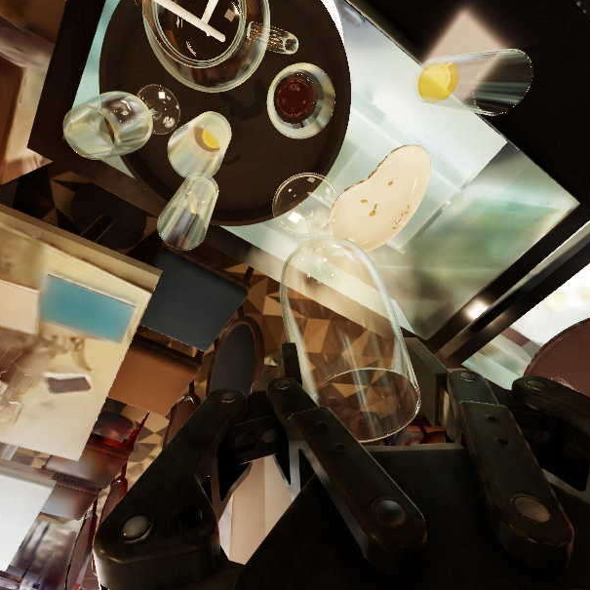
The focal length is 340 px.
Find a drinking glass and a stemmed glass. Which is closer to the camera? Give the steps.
Drinking glass: at (303, 105), depth ≈ 48.7 cm
Stemmed glass: at (345, 310), depth ≈ 14.6 cm
Comparison: 14.6 < 48.7
Closer to the camera: stemmed glass
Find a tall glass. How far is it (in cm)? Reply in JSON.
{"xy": [190, 159], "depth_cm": 44.1}
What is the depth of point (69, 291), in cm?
115.6
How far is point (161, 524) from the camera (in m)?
0.07
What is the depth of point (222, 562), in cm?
6.8
